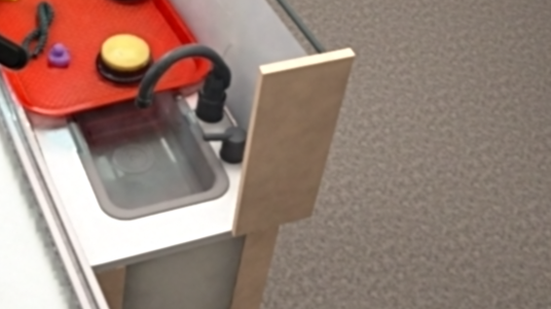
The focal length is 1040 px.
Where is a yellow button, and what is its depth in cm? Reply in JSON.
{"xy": [115, 52], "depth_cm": 154.0}
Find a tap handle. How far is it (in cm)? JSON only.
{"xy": [227, 153], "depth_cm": 144.2}
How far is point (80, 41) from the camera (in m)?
1.611
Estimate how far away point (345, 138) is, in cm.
256.9
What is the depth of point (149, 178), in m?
1.493
